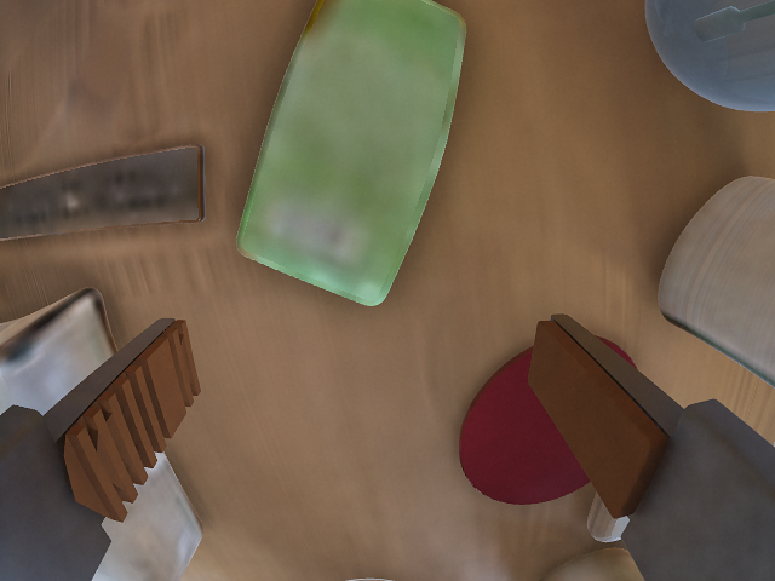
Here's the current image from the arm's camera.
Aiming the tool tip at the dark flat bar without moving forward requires 104 mm to the left and 35 mm up.
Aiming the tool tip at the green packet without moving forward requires 2 mm to the right and 31 mm up.
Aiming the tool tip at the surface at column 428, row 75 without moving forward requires 18 mm to the right and 60 mm up.
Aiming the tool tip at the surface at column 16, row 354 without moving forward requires 104 mm to the left and 7 mm down.
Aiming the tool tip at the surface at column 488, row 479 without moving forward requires 50 mm to the right and 88 mm down.
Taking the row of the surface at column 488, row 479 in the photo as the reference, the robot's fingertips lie above it.
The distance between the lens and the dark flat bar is 111 mm.
